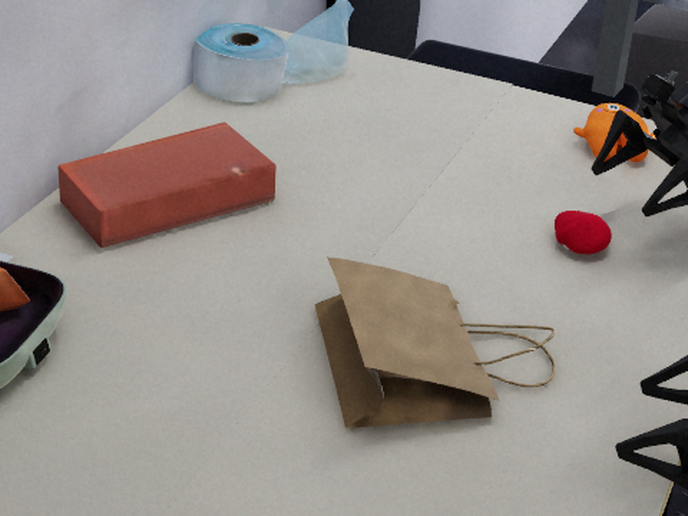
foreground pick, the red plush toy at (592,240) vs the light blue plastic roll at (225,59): The red plush toy
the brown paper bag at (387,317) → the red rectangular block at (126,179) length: 0.40m
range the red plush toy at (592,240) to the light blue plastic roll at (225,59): 0.59m
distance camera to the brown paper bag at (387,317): 1.40m
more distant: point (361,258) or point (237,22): Point (237,22)
